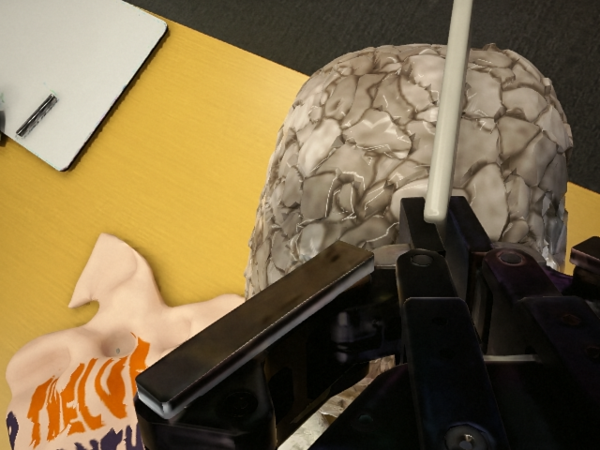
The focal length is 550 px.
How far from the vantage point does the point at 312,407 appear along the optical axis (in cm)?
12.0

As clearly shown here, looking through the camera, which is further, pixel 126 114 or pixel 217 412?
pixel 126 114

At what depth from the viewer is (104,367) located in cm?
45.4

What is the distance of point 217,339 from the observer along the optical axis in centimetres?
9.7

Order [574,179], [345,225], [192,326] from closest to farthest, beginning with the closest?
[345,225] → [192,326] → [574,179]

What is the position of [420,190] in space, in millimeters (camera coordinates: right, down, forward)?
(40, -11, 180)

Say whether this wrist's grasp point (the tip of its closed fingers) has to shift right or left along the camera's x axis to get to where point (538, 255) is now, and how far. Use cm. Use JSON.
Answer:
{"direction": "right", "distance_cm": 1.9}

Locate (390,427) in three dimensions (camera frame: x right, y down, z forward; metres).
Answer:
(0.014, 0.031, 0.085)

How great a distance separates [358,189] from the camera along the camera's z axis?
0.187m

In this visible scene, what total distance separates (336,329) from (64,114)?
56.3 centimetres

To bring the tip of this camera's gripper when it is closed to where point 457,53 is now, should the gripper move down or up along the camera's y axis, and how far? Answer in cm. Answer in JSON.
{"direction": "up", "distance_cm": 5.2}

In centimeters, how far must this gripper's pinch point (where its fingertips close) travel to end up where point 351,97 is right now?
6.1

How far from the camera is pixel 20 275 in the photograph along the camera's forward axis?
568mm

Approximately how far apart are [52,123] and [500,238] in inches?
21.74

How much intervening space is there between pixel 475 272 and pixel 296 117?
0.113 meters

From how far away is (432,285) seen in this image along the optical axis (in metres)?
0.116

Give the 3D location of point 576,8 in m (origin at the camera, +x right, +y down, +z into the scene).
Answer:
(0.645, -0.505, 1.282)

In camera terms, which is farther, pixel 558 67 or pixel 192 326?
pixel 558 67

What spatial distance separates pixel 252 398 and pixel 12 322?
0.549 metres

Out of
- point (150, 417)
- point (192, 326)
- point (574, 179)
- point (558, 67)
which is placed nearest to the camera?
point (150, 417)

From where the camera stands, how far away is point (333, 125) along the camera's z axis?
0.198 metres

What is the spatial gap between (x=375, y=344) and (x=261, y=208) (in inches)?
4.75

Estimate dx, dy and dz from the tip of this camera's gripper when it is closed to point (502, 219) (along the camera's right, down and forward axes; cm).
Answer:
(2.3, -0.2, 0.2)

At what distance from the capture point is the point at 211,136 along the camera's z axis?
559 millimetres

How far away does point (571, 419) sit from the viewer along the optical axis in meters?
0.085

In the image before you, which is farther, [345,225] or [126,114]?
[126,114]

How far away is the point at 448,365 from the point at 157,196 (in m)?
0.498
